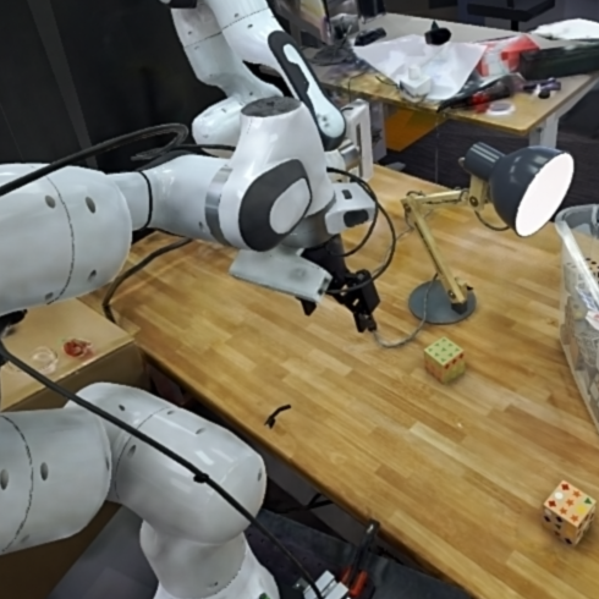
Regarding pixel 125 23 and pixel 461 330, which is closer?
pixel 461 330

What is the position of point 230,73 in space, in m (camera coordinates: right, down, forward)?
(-0.155, -0.513, 1.483)

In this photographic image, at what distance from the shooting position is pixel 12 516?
521 millimetres

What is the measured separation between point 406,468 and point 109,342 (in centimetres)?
72.9

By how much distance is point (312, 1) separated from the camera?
7.284 ft

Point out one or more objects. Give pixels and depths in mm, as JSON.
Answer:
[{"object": "puzzle cube", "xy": [437, 361], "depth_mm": 1245}]

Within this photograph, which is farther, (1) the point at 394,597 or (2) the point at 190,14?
(2) the point at 190,14

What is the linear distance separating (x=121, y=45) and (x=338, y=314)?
146.5cm

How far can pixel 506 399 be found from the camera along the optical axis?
1217 millimetres

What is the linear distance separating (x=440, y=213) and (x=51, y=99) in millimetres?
1400

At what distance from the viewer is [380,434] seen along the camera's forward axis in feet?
3.962

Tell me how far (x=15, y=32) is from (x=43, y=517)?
1981 mm

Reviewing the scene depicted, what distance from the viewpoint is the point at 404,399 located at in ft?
4.135

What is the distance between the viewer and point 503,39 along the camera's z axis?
7.248ft

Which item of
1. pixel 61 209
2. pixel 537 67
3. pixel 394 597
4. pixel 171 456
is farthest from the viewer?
pixel 537 67

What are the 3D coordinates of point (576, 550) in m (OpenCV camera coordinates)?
(0.416, 0.376, 0.982)

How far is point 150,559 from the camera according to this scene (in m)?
0.767

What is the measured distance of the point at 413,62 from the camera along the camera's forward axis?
7.367ft
